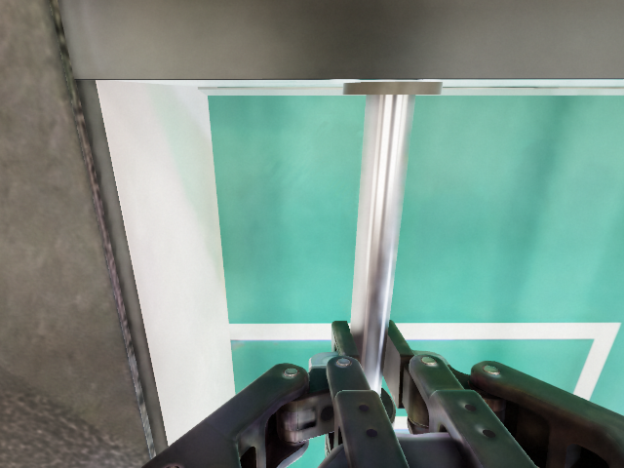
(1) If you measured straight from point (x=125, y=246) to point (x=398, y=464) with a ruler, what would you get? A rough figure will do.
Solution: ~3 inches
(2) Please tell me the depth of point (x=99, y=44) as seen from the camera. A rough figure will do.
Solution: ~3 inches
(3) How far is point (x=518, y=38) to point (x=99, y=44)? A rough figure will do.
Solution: ~4 inches
